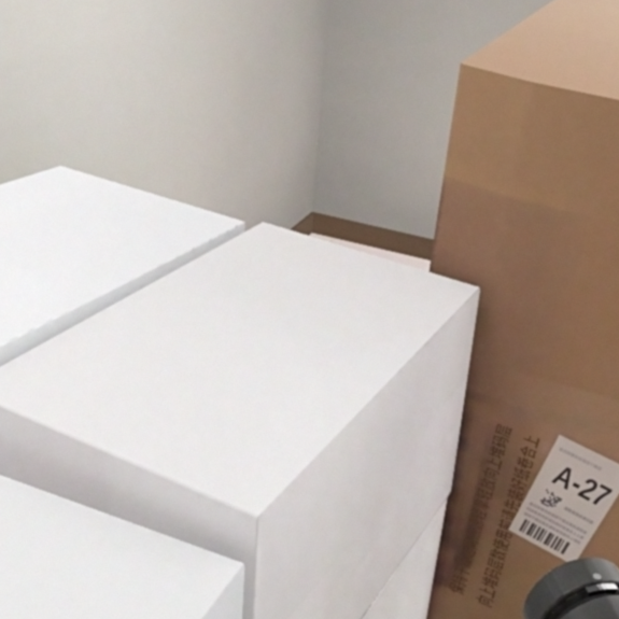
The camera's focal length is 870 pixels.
Relative to the camera, pixel (327,312) sits at a depth of 0.684 metres.
The distance from pixel (54,215) to pixel (352,504) is 0.388 metres.
The camera sees pixel (12,363) at a depth of 0.598 metres.
Of the two, pixel (283,504) and pixel (54,215), the one nearest the camera is pixel (283,504).
Comparing pixel (352,504) and pixel (230,272), the smaller distance from the camera belongs to pixel (352,504).
